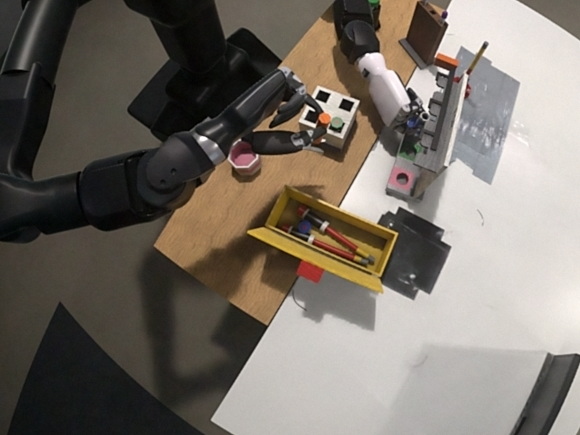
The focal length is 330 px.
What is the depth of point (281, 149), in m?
0.424
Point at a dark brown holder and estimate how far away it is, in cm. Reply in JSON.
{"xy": [428, 28], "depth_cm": 65.6}
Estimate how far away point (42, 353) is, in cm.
106.8
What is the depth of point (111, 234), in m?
1.317
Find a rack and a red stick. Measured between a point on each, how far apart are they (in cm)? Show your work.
Rack: at (411, 178), depth ≈ 62.7 cm
Red stick: at (300, 235), depth ≈ 58.2 cm
Difference across the image ≈ 23.6 cm
Depth difference = 62.7 - 58.2 = 4.5 cm
Distance = sqrt(difference across the image^2 + depth difference^2) = sqrt(23.6^2 + 4.5^2) = 24.0 cm
